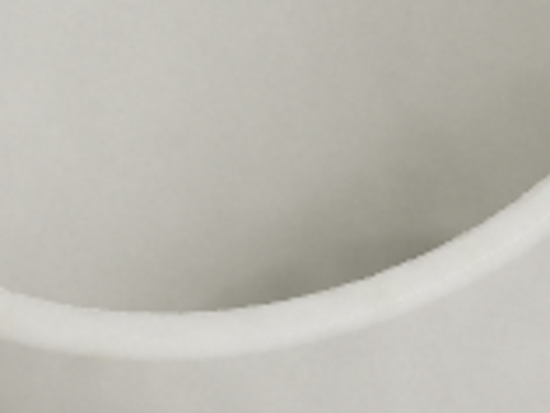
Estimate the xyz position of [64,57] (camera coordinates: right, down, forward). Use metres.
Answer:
(-0.018, -0.013, 0.586)

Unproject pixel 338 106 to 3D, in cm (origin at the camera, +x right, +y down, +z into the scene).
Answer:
(0.6, -0.9, 60.3)

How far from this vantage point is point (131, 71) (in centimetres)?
59.2

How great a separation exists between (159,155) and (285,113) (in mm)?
12

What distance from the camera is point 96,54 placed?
1.931 feet

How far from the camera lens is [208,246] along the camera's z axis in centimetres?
61.1

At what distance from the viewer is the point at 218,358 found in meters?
0.512

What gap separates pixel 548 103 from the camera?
0.596 m

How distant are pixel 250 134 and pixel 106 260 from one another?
0.017 m

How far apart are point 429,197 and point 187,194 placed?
0.022 metres

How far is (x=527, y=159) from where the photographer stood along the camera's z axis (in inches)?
23.76

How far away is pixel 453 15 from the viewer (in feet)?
1.942

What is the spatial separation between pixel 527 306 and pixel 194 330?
0.026 meters

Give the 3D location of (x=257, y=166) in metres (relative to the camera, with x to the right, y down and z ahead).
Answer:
(-0.002, -0.004, 0.607)

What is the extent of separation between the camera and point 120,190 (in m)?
0.600

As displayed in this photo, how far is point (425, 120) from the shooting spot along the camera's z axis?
1.980 ft

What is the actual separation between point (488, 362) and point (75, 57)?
0.080 meters
